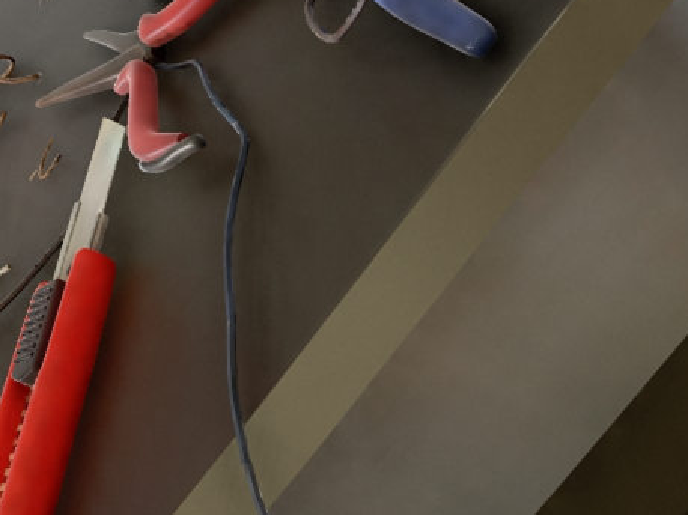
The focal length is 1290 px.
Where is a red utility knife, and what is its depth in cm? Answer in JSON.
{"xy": [63, 327], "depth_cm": 37.4}
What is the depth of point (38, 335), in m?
0.38
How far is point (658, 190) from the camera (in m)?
1.06
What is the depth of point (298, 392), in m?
0.31
